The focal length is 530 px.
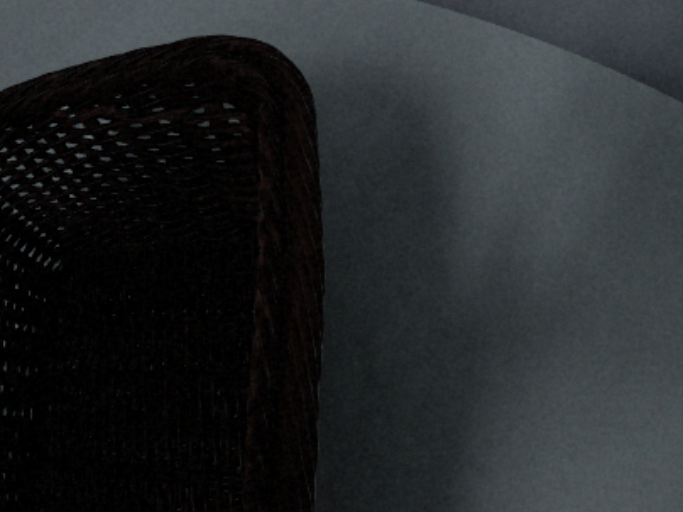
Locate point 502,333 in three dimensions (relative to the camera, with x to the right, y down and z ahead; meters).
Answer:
(0.066, 0.031, 0.205)

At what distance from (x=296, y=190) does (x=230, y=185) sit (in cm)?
8.0

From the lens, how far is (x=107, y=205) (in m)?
0.211

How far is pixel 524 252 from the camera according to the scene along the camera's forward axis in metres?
0.215

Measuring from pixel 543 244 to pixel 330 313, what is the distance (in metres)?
0.096

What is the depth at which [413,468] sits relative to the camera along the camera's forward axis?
19.3cm

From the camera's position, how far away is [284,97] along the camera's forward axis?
0.139 m

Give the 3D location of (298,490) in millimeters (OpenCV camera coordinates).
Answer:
(-8, 49, 102)

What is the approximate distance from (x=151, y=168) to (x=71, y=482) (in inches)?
5.84

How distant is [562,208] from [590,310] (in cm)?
4.6

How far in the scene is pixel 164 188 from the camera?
0.667 ft

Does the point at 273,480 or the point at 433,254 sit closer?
the point at 273,480

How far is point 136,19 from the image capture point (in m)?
0.328

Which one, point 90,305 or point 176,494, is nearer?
point 176,494

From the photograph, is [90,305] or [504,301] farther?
[90,305]

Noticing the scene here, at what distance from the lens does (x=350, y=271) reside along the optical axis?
22.8 centimetres

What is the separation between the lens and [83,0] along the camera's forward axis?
357 mm
